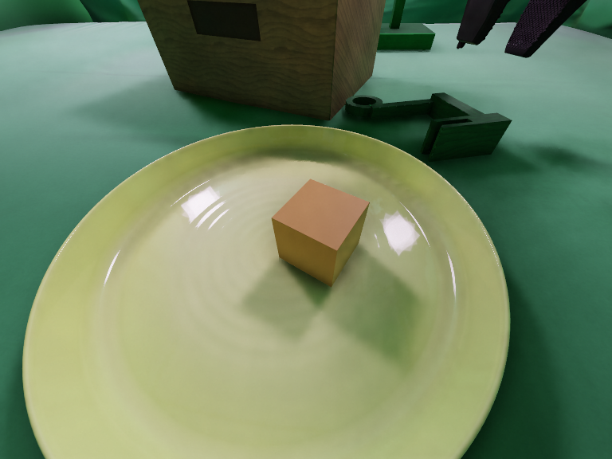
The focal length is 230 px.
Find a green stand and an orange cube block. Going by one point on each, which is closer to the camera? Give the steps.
Green stand: at (406, 33), depth ≈ 34.5 cm
Orange cube block: at (312, 214), depth ≈ 9.2 cm
Depths: 9.2 < 34.5
Closer to the camera: orange cube block
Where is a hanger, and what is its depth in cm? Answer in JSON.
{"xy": [474, 126], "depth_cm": 15.0}
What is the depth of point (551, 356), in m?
0.088
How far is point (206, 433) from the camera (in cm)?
7.3
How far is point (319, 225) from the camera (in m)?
0.089
